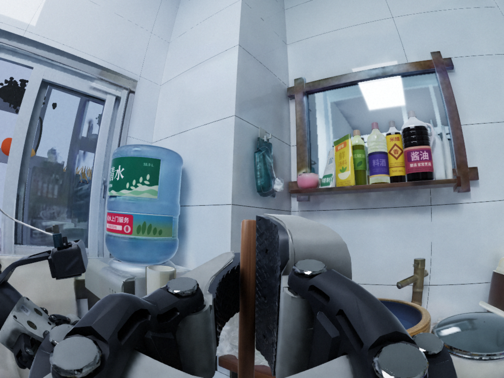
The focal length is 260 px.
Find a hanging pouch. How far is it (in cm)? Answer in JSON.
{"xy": [265, 157], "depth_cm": 95.4}
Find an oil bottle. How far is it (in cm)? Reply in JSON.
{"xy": [361, 176], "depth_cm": 90.6}
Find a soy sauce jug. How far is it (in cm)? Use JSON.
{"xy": [419, 139], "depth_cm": 75.5}
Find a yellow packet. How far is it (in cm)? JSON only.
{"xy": [342, 171], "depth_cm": 93.6}
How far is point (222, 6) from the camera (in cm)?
101.5
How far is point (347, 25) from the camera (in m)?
1.074
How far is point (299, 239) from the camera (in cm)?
6.7
